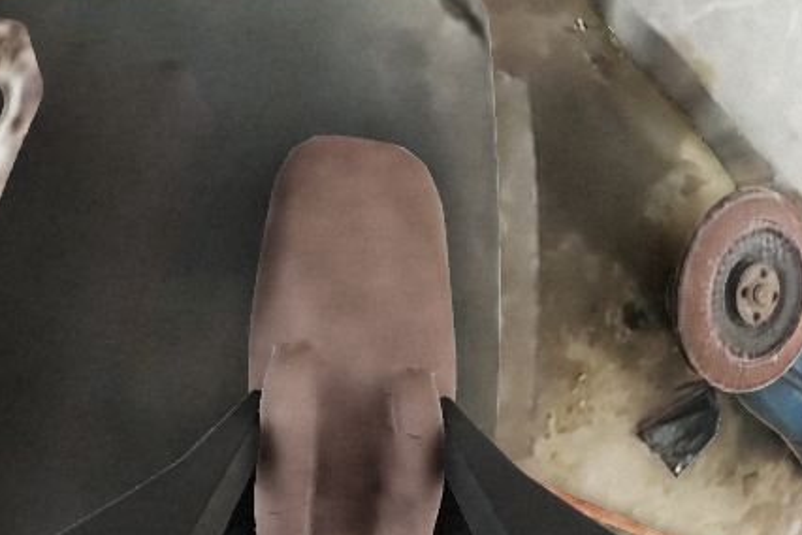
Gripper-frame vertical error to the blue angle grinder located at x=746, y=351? Down: 3.1 inches.
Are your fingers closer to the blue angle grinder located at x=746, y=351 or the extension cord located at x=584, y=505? The blue angle grinder.
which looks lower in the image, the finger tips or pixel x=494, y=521 Pixel x=494, y=521.
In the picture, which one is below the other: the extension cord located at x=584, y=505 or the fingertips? The extension cord located at x=584, y=505.
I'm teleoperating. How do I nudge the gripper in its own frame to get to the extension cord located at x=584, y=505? Right: 5.9 inches, down: 8.6 inches, forward: 4.7 inches.
